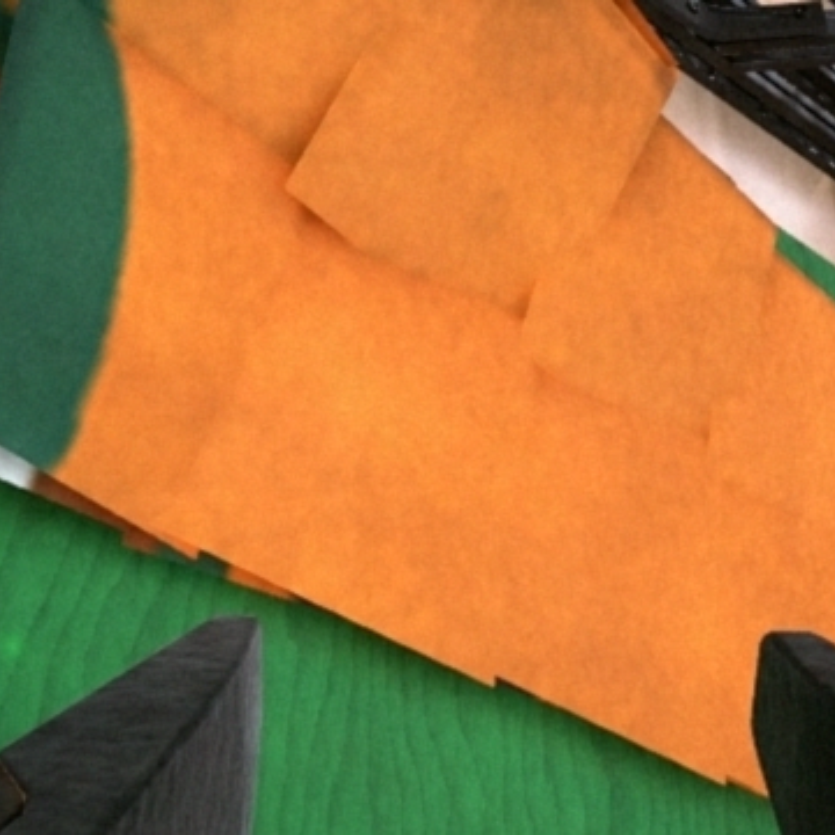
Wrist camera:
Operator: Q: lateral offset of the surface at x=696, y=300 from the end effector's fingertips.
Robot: Right: 6.8 cm.
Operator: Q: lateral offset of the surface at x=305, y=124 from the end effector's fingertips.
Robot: Left: 3.1 cm.
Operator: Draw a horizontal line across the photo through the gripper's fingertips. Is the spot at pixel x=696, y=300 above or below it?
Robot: Above.
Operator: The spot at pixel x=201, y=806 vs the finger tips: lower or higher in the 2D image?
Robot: Lower.
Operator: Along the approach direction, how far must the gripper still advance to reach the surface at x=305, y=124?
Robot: Roughly 16.3 cm.
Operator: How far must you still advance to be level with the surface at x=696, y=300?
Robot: Roughly 22.1 cm.
